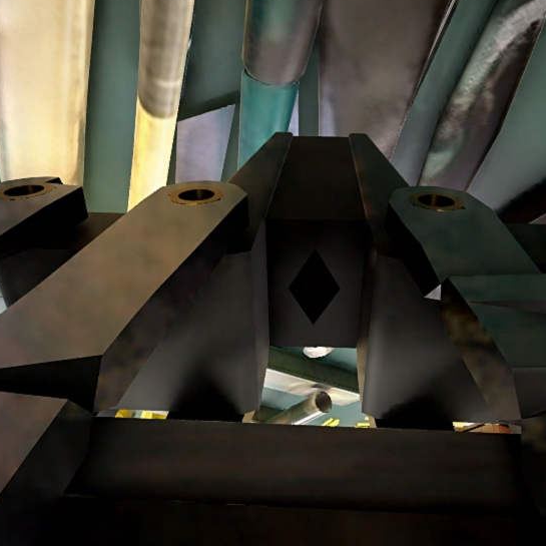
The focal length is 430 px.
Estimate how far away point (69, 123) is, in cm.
17.5
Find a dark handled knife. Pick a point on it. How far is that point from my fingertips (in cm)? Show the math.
Where the fingertips would meet: pixel (319, 181), depth ≈ 10.8 cm
Dark handled knife: pixel (501, 44), depth ≈ 16.0 cm
Ahead = object depth − fingertip depth = 16.0 − 10.8 = 5.2 cm
Right of the fingertips ≈ 7.0 cm
Down from the fingertips ≈ -6.1 cm
Total distance = √(ahead² + right² + down²) = √(5.2² + 7.0² + (-6.1)²) = 10.6 cm
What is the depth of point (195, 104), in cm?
19.3
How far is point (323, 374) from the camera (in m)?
0.401
